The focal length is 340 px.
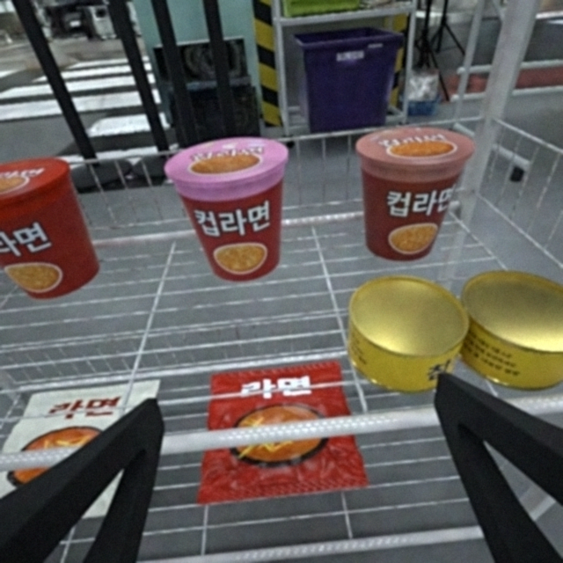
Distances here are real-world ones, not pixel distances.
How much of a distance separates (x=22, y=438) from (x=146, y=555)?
22.6cm

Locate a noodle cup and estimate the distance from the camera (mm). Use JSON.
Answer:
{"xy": [397, 226], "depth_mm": 307}

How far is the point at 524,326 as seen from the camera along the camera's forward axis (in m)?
0.21

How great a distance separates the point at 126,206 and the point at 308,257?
737 millimetres

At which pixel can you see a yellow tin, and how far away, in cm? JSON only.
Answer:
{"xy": [386, 350], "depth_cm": 20.5}

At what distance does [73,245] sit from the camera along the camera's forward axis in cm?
32.2

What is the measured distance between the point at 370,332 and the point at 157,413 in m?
0.14

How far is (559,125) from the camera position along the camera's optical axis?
1.50m

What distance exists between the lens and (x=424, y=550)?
0.42 meters

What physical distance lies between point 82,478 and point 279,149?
0.28 metres

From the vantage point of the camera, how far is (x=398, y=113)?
1.55 m

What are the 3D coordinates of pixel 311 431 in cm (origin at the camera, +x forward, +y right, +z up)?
(20.3, 1.8, -8.9)

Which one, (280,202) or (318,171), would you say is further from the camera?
(318,171)

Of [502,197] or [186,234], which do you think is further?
[502,197]

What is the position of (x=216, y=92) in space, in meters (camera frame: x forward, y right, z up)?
(1.501, -0.283, 0.826)

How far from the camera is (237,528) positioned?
0.45 meters

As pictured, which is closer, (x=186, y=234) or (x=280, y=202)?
(x=280, y=202)

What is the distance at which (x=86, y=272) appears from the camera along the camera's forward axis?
345 millimetres

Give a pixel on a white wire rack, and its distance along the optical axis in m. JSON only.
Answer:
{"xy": [509, 31], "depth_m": 0.294}

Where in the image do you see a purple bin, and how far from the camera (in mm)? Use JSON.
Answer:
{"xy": [357, 73], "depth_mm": 1267}

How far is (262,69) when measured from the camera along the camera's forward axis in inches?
65.32
